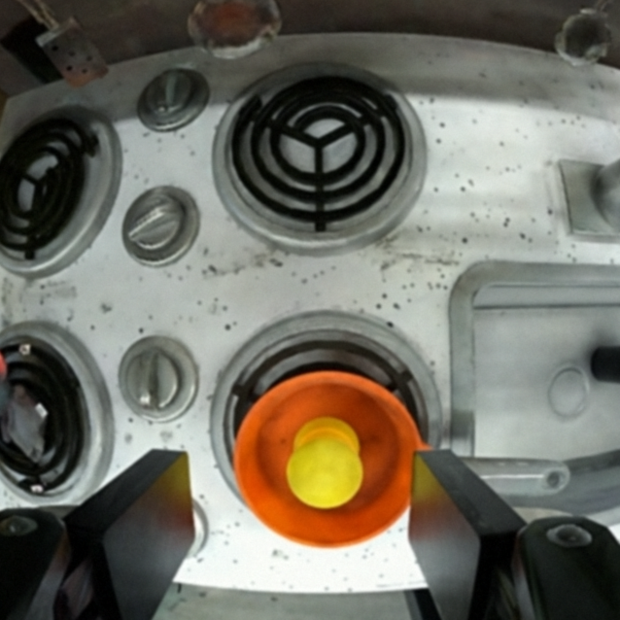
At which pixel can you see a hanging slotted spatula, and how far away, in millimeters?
[63, 41], 161 millimeters

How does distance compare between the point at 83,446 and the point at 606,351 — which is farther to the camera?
the point at 606,351

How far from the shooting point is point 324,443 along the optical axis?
163 mm

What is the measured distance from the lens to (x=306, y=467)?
15.9 cm

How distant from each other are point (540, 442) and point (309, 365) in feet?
0.70

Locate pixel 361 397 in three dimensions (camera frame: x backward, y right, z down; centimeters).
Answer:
(-20.6, 2.7, 4.5)

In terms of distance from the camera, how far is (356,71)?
9.11 inches

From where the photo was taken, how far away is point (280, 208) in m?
0.22

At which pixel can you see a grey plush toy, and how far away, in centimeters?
[7,404], 20.6 centimeters

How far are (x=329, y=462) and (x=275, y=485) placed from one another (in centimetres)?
6.2

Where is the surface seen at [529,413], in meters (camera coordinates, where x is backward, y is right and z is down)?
(-0.283, 0.173, 0.082)

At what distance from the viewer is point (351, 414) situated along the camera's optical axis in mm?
205

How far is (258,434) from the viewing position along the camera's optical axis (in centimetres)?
20.1

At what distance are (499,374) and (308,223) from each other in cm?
18.7

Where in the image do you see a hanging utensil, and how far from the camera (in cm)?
[222,23], 17.3 cm

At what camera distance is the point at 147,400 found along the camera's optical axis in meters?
0.21

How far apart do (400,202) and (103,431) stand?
0.743 feet

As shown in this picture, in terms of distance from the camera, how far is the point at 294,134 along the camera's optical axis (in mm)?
229

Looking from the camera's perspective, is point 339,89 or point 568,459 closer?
point 339,89

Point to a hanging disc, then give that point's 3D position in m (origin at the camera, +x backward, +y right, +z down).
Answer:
(584, 39), at (-0.161, 0.159, -0.158)

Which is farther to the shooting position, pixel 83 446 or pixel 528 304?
pixel 528 304
